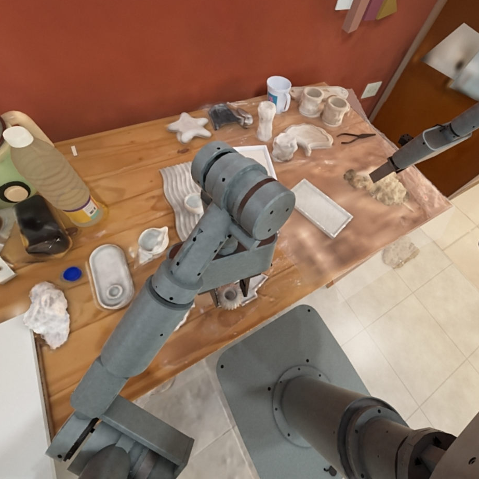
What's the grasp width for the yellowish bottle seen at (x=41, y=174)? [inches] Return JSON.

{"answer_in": 3.3}

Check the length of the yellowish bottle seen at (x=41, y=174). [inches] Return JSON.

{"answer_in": 8.6}

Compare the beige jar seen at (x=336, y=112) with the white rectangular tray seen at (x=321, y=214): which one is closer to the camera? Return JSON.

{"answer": "white rectangular tray"}

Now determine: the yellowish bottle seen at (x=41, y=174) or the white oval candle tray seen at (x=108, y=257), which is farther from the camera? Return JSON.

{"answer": "white oval candle tray"}

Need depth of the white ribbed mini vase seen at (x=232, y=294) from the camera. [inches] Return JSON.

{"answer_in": 19.5}

